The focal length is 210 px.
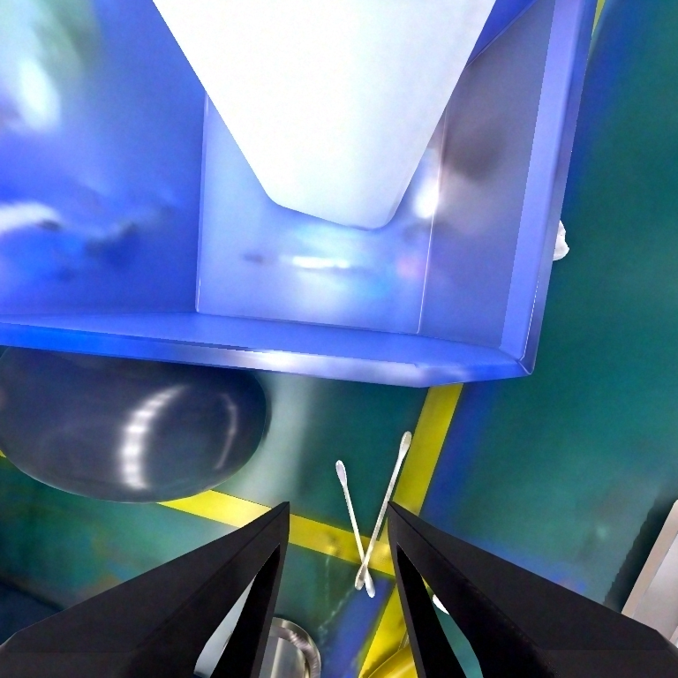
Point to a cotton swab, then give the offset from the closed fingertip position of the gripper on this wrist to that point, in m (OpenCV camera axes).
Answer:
(342, 472), offset (0.002, -0.016, 0.006)

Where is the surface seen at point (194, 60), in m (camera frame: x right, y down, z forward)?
(-0.027, -0.052, 0.040)

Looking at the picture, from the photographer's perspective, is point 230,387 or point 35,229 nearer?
point 35,229

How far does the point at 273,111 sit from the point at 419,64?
0.098 feet

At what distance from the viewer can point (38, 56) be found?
0.144ft

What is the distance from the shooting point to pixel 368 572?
0.335 ft

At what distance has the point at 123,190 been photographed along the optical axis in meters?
0.061

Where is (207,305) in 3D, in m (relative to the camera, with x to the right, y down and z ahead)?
(-0.058, -0.015, 0.093)

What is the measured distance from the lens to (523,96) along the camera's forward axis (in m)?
0.065

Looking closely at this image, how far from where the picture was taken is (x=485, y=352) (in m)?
0.065

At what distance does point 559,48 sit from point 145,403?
0.515 feet

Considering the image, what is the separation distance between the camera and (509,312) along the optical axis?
0.066m

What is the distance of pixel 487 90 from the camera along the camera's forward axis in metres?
0.074

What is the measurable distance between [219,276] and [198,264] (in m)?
0.010

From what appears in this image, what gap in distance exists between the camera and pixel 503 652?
30 millimetres

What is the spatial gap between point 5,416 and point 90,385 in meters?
0.029

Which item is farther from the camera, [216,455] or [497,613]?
[216,455]
